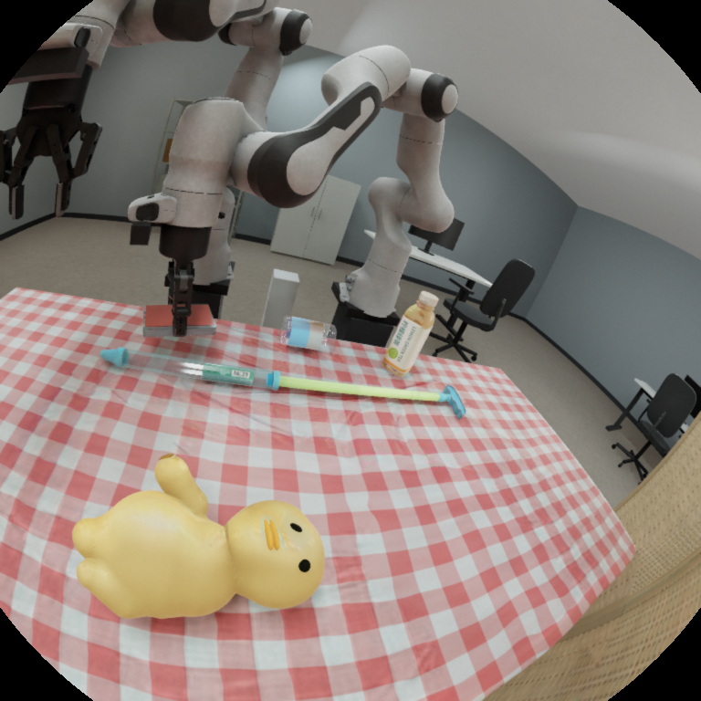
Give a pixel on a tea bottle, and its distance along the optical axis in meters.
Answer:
(402,346), 0.617 meters

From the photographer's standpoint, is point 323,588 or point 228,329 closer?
point 323,588

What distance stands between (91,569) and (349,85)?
0.60 m

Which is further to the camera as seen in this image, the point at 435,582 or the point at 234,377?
the point at 234,377

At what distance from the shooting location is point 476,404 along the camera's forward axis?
0.66m

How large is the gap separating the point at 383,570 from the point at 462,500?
184mm

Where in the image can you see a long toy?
(233, 375)

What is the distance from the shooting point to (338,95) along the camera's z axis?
32.2 cm

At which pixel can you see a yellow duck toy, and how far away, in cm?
(200,573), 14.8 cm

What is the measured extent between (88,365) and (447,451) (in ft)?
2.06

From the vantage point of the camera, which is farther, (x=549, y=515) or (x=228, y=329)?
(x=228, y=329)

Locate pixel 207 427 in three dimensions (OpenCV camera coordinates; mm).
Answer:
(-194, 105, 367)

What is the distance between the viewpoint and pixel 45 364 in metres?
0.30

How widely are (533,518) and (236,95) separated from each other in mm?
1027

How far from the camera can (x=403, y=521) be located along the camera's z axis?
1.124 feet

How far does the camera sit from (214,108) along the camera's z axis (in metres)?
0.25

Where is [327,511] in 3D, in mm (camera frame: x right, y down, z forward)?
(-28, 194, 325)

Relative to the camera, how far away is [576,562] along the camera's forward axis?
1.036 feet

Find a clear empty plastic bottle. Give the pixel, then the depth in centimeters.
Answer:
(319, 338), 59.4 centimeters

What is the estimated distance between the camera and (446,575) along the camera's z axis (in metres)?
0.28

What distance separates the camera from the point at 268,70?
0.45m
